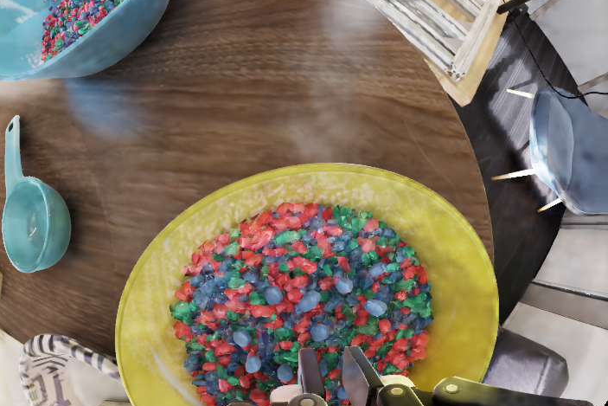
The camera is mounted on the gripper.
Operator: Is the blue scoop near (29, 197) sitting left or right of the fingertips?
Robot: Left.
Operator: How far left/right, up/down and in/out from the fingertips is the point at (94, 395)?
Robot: Left by 17.0 cm, then down by 8.5 cm, then forward by 4.1 cm.
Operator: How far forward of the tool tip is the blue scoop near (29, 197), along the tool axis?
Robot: 3.0 cm.
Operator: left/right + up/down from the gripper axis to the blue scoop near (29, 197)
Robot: Left by 20.4 cm, then up by 7.5 cm.
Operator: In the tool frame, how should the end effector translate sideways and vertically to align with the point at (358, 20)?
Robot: Right by 3.7 cm, then up by 20.8 cm.
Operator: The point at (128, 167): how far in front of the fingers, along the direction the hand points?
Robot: 4.5 cm.
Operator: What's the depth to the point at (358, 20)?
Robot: 17.6 cm.
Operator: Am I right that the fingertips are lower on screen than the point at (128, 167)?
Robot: Yes.
